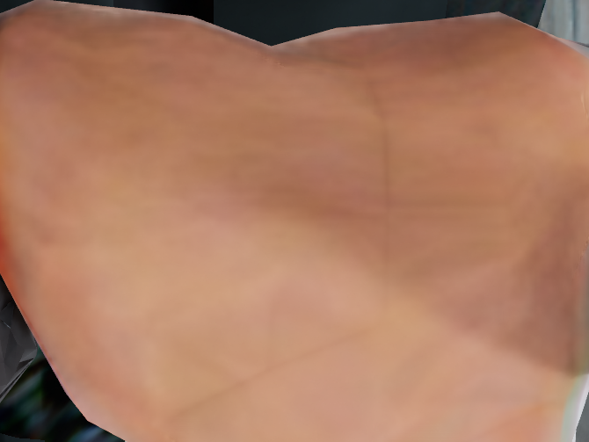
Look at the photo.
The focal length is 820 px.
From where this photo was taken, how far away is the orange-brown folded garment at [330, 246], in mm?
70
From where this photo was taken, how far away is point [423, 44], in mm?
81
From where this photo was taken, how far away is point [393, 140], in mm?
72
From where this photo was taken, how far away is point [11, 358], in mm?
92
From where this photo was taken, how far away is point [411, 154], in mm?
72
From where this photo was taken, how far away is point [461, 390], in mm?
75
